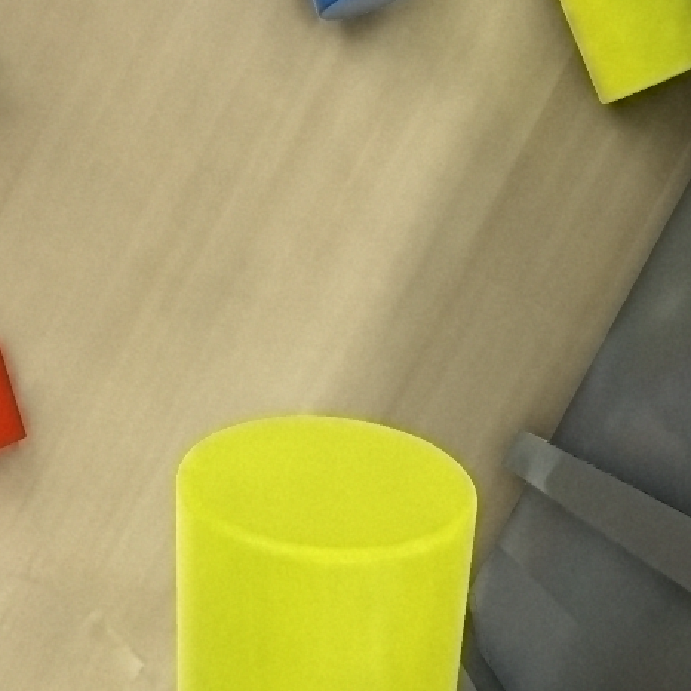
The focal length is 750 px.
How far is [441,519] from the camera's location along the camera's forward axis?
6.9cm

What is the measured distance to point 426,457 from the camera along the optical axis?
8.1 centimetres

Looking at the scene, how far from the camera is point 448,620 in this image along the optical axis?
0.071 meters

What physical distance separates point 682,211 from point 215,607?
20.8 cm

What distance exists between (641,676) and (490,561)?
3.01 inches

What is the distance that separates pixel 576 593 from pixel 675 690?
0.133 ft

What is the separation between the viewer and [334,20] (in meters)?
0.206

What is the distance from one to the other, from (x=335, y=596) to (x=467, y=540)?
0.56 inches

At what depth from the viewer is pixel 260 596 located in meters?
0.065

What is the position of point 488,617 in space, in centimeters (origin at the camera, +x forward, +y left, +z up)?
(22.3, -3.7, -7.6)

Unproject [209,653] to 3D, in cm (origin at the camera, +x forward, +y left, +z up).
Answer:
(7.0, 1.3, -2.8)

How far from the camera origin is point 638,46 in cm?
20.4

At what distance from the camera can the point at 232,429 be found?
0.275 feet

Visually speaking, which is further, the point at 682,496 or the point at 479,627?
the point at 479,627

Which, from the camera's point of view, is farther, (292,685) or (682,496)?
(682,496)

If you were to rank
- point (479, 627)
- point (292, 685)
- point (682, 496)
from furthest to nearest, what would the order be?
point (479, 627)
point (682, 496)
point (292, 685)

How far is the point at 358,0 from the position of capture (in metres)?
0.194
